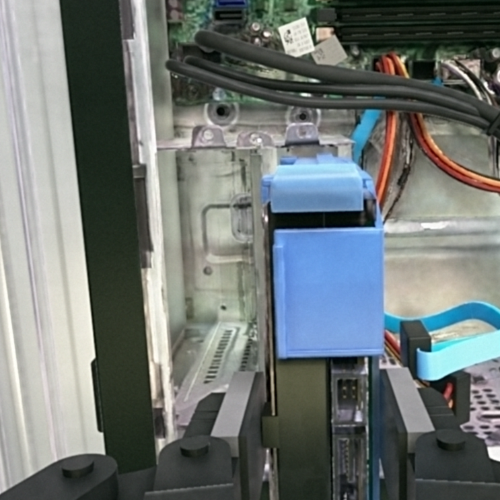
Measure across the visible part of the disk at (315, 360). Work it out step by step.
Real size ~ 2.6 cm
Endpoints: (264, 361), (379, 360)
Size in the image = sqrt((379 - 264)**2 + (361 - 360)**2) = 115 px
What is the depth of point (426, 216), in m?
0.407
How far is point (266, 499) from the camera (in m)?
0.270
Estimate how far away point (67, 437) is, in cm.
45.2
